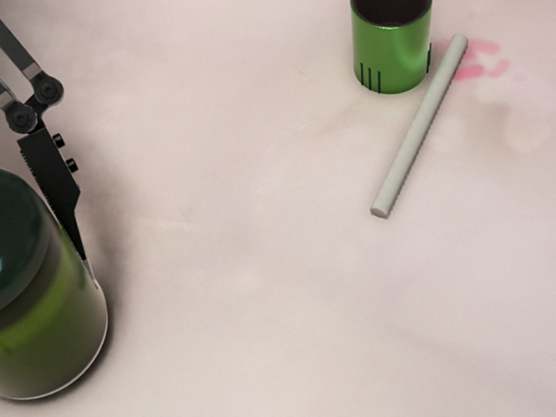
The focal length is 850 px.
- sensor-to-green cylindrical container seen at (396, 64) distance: 14.8 inches
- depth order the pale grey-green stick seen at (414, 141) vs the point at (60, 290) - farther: The pale grey-green stick seen at (414, 141)
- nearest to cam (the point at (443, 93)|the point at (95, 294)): The point at (95, 294)
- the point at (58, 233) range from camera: 11.4 inches
